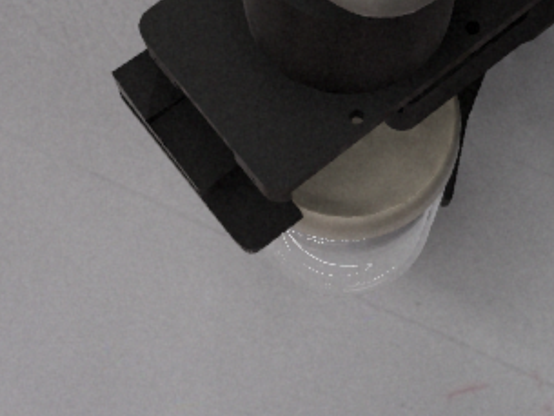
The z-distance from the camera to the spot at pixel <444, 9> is 10.3 inches.
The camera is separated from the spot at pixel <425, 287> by 19.3 inches.
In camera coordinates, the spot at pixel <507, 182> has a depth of 19.7 inches.
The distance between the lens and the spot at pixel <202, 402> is 18.9 inches.
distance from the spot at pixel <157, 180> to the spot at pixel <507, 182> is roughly 6.6 inches
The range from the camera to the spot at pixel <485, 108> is 20.1 inches.
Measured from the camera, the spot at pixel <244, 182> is 12.2 inches away.
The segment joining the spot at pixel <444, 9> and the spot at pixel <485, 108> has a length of 10.1 inches.
